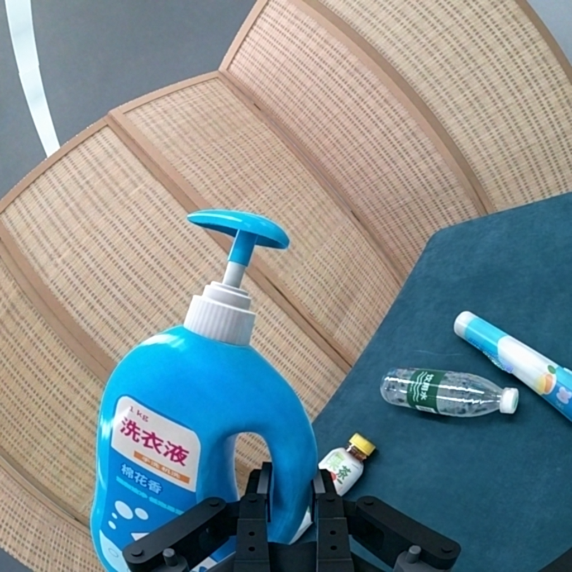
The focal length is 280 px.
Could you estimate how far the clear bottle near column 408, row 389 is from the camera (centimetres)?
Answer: 38.0cm
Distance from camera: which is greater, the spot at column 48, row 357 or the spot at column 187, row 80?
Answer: The spot at column 187, row 80
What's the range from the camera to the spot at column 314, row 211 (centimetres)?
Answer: 100.4cm
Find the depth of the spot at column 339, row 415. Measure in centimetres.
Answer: 52.4cm
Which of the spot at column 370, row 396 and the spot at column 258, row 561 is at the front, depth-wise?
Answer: The spot at column 258, row 561
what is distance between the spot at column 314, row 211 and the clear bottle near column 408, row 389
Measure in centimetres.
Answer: 75.9cm
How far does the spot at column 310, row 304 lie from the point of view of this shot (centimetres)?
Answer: 90.4cm
